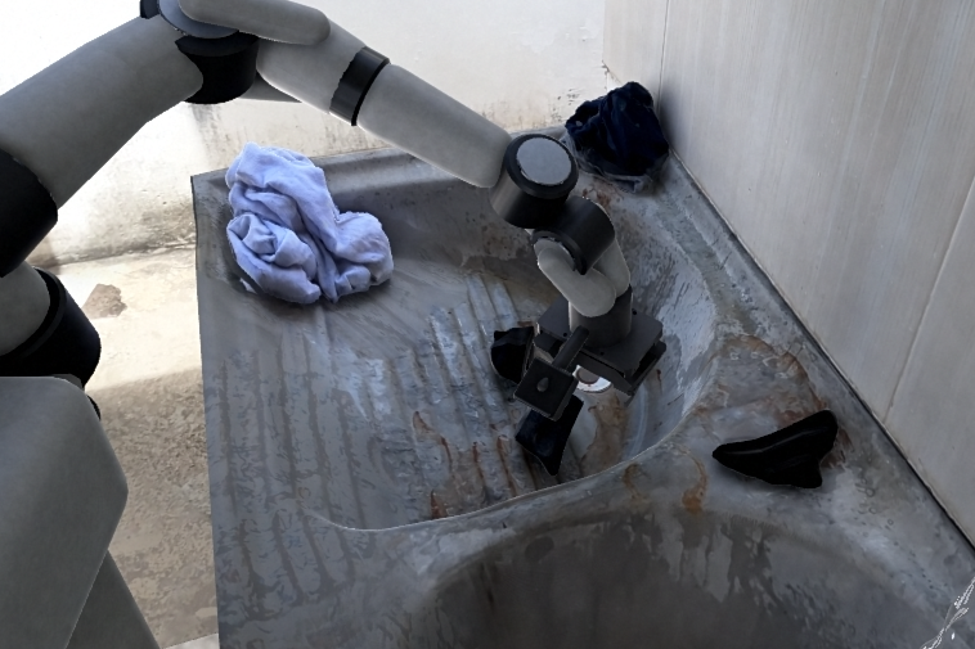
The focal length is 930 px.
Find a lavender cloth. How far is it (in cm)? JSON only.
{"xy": [295, 261], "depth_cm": 105.5}
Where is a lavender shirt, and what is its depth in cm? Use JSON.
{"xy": [293, 174], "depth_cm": 110.7}
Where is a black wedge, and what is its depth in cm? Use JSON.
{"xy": [762, 458], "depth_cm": 87.9}
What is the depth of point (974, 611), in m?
0.767
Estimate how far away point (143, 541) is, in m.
1.987
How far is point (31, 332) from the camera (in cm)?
61.1
